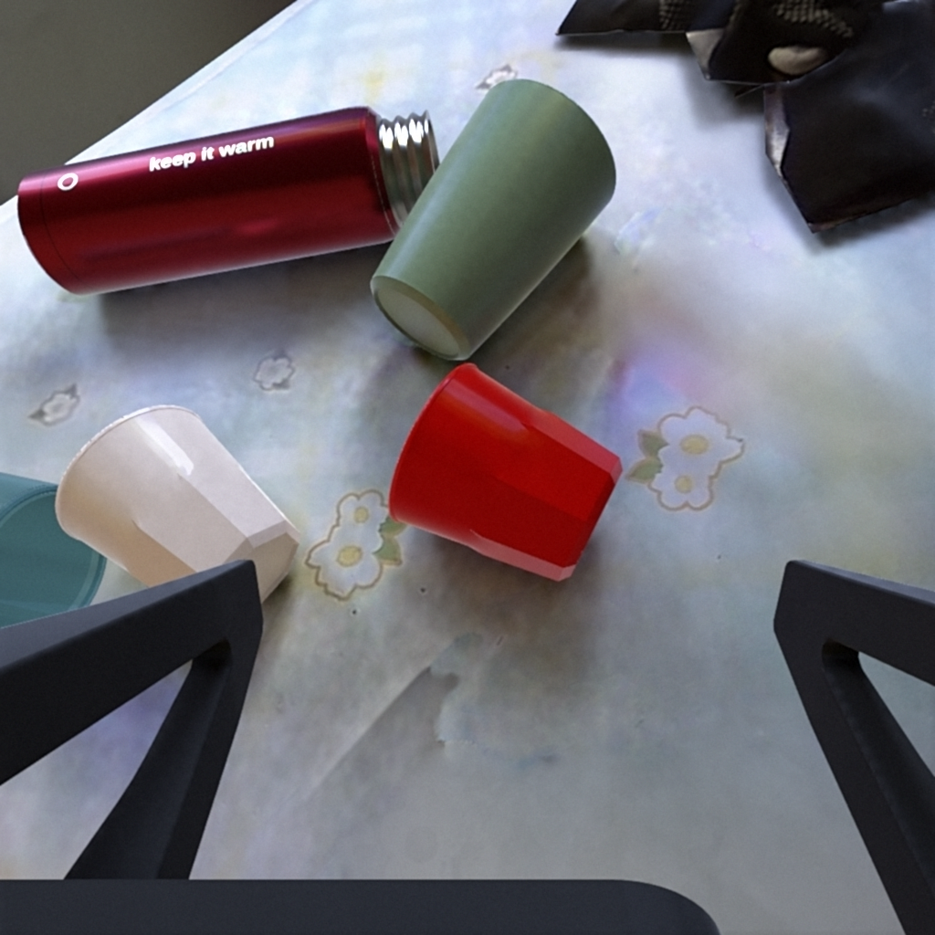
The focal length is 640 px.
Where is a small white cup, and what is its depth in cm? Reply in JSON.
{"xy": [202, 513], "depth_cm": 22.1}
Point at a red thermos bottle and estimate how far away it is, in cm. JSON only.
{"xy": [349, 172], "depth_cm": 28.7}
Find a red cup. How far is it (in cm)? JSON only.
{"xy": [499, 445], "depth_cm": 20.7}
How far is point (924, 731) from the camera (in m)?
0.202
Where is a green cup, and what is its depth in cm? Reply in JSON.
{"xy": [462, 251], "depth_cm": 25.1}
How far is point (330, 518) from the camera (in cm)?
26.9
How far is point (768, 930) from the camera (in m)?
0.186
